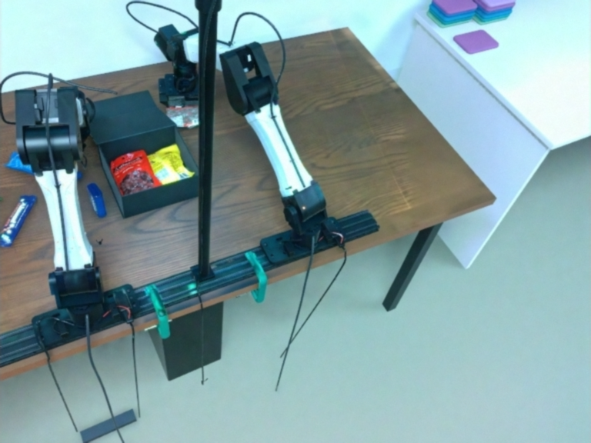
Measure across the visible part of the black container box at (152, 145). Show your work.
Actual size ≈ 20.8 cm
Endpoints: (100, 164), (181, 136)
Size in the image = √((181 - 100)² + (164 - 136)²) = 86 px
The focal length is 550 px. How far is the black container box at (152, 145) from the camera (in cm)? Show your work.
Distance from the camera = focal length · actual size / size in the image = 550 · 20.8 / 86 = 133.0 cm
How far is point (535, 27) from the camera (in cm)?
206.7
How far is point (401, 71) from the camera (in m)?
2.239
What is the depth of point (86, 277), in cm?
101.1
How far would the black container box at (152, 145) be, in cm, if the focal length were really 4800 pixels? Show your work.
Distance from the camera = focal length · actual size / size in the image = 4800 · 20.8 / 86 = 1160.9 cm
